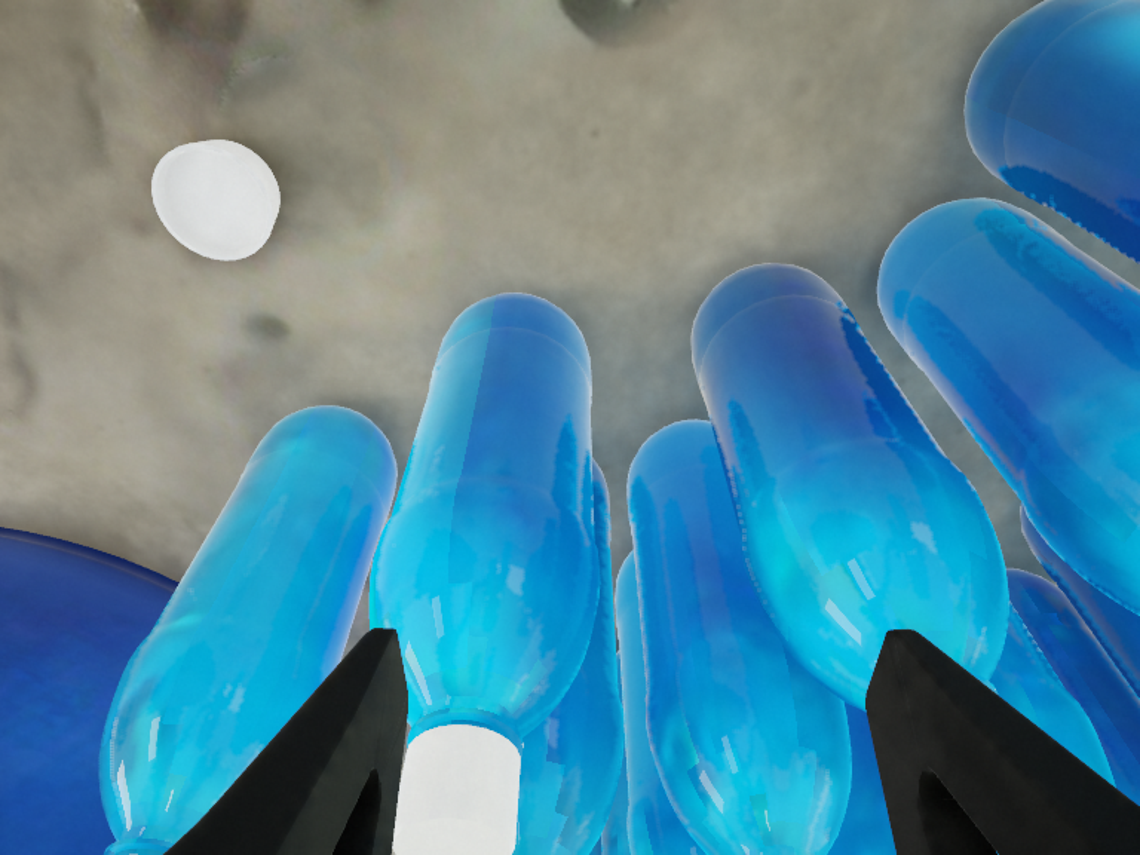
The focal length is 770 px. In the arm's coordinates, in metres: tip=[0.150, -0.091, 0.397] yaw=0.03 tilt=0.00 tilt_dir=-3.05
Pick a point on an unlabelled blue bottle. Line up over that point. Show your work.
Unlabelled blue bottle: at (492, 492)
Where the gripper would land: (592, 114)
Gap right in the image ≈ -0.033 m
Gap up in the image ≈ -0.076 m
Image right, in the arm's axes = (cos(yaw), sin(yaw)) = (cos(0.03), sin(0.03)) = (1.000, 0.030)
Image up, in the arm's axes = (-sin(yaw), cos(yaw)) = (-0.030, 1.000)
Move = gap right * image right + gap up * image up = -0.033 * (1.000, 0.030) + (-0.076) * (-0.030, 1.000) = (-0.031, -0.077) m
Goal = tip + move = (0.150, -0.091) + (-0.031, -0.077) = (0.119, -0.168) m
Distance to move = sqrt((-0.031)^2 + (-0.077)^2) = 0.083 m
Already lined up (within 0.02 m)? 0.083 >= 0.02, so no
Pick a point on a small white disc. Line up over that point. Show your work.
Small white disc: at (201, 201)
Where the gripper would land: (592, 114)
Gap right in the image ≈ -0.178 m
Gap up in the image ≈ -0.034 m
Image right, in the arm's axes = (cos(yaw), sin(yaw)) = (cos(0.03), sin(0.03)) = (1.000, 0.030)
Image up, in the arm's axes = (-sin(yaw), cos(yaw)) = (-0.030, 1.000)
Move = gap right * image right + gap up * image up = -0.178 * (1.000, 0.030) + (-0.034) * (-0.030, 1.000) = (-0.177, -0.039) m
Goal = tip + move = (0.150, -0.091) + (-0.177, -0.039) = (-0.027, -0.130) m
Distance to move = sqrt((-0.177)^2 + (-0.039)^2) = 0.181 m
Already lined up (within 0.02 m)? 0.181 >= 0.02, so no
